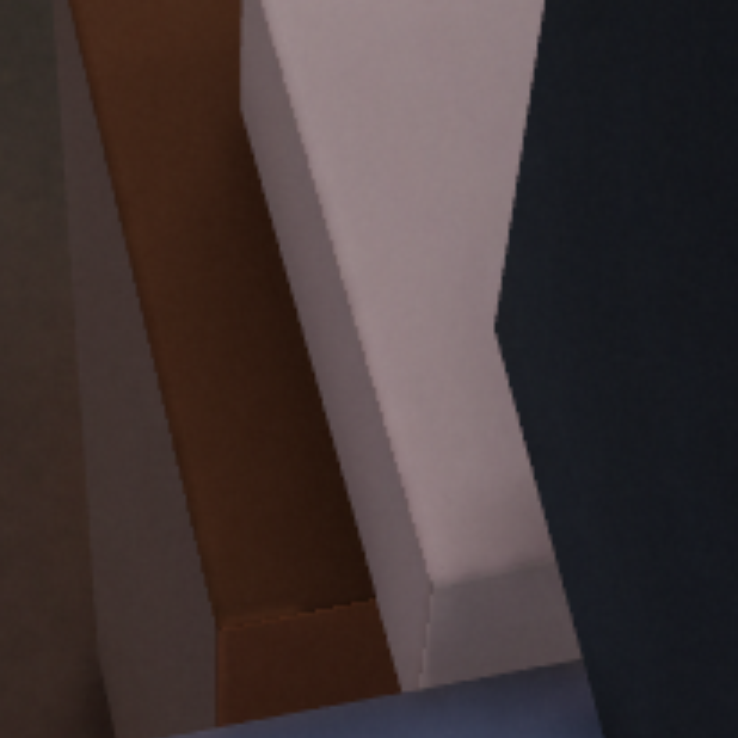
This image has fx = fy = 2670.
Out of the spot at (603, 446) and the spot at (528, 66), the one further from the camera is the spot at (528, 66).
Depth-wise, of the spot at (205, 349) and the spot at (503, 574), the nearer is the spot at (503, 574).
The 3D distance between the spot at (205, 349) and the spot at (603, 446) comes to 14.8 cm.
Measured point to point, the spot at (528, 66) and the spot at (503, 574) are 9.9 cm apart.
The spot at (446, 542) lies at roughly 40.9 cm from the camera.
The scene depth at the spot at (277, 660) is 46.6 cm.
The z-distance from the camera to the spot at (456, 12) is 46.8 cm.
